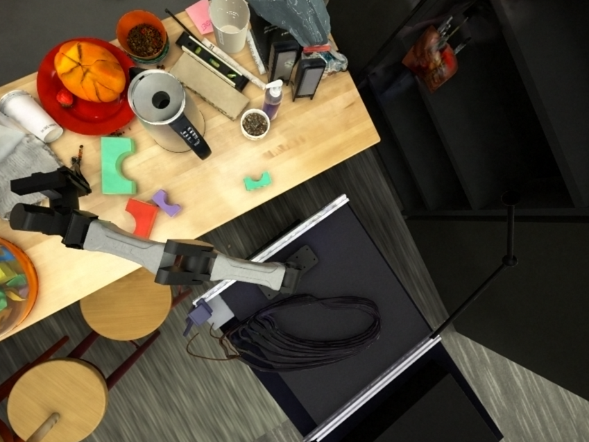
[INFO] the electric kettle at column 158, row 112 distance from viewpoint: 0.589 m
[INFO] estimated 3D distance, the white cup at column 43, row 126 to the stool at column 70, row 391: 0.980 m
[INFO] direct distance the electric kettle at column 158, row 112–the spot at column 522, row 6: 1.135 m
[INFO] range to the spot at column 452, row 179: 1.743 m
[INFO] the large green block at column 110, row 176 camera range: 0.752 m
[INFO] the white cup at column 43, row 126 distance from viewpoint: 0.699 m
[INFO] distance from camera to the stool at column 70, row 391: 1.065 m
[INFO] greater camera distance (the spot at column 382, row 195, the spot at column 564, row 34): the spot at column 382, row 195
